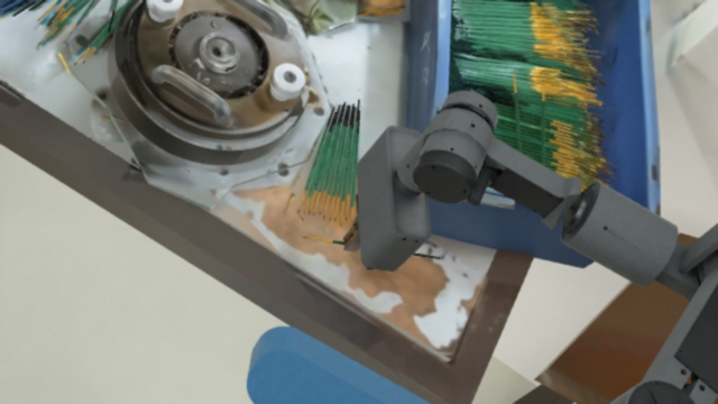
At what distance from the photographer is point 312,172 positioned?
1.63 meters

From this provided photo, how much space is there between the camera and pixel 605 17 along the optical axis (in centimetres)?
188.0

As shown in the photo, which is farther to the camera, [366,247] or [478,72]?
[478,72]

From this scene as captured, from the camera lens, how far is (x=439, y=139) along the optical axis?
1.25m

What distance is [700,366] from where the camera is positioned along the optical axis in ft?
3.79

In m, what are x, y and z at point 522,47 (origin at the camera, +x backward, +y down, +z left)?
(-1.744, -0.206, -0.218)

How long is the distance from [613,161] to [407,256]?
1.473 ft

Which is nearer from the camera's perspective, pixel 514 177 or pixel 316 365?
pixel 316 365

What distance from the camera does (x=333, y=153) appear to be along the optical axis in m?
1.66

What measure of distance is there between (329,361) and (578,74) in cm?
106.1

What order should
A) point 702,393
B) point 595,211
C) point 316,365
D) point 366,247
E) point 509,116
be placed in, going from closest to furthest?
1. point 316,365
2. point 702,393
3. point 595,211
4. point 366,247
5. point 509,116

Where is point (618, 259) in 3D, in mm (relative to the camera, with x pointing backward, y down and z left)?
(-1284, 57, -255)

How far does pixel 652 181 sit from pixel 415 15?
0.40 metres

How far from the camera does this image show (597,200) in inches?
50.09

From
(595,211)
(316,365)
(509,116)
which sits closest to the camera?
(316,365)

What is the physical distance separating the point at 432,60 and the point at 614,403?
0.63m

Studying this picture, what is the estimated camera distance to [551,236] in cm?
166.1

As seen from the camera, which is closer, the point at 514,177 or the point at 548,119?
the point at 514,177

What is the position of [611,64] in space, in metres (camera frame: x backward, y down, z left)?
(-1.824, -0.191, -0.353)

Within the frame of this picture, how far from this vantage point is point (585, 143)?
5.701 ft

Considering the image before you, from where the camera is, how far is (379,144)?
4.759ft

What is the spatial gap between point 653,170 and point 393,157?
418 millimetres

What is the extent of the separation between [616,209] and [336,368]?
55.4 centimetres
